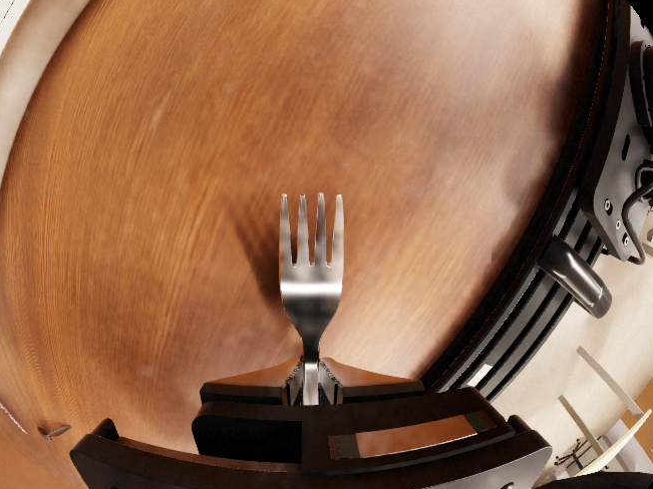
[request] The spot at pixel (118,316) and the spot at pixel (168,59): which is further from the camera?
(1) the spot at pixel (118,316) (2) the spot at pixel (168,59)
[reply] 1
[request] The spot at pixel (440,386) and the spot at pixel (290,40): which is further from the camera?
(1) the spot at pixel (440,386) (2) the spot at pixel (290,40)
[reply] 1
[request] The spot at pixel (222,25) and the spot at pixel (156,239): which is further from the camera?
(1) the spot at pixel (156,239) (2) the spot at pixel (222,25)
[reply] 1
